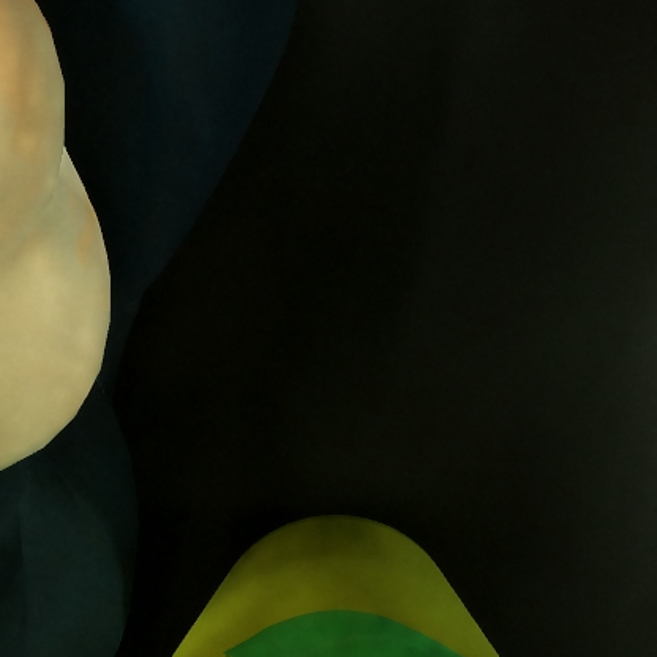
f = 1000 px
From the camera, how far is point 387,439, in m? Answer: 0.221 m.
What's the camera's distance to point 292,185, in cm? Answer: 21.2 cm.
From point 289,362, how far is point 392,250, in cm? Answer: 3.3 cm.
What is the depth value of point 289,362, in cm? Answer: 21.8 cm.
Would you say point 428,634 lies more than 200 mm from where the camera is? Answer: No.
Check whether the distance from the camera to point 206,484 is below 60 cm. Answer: Yes.
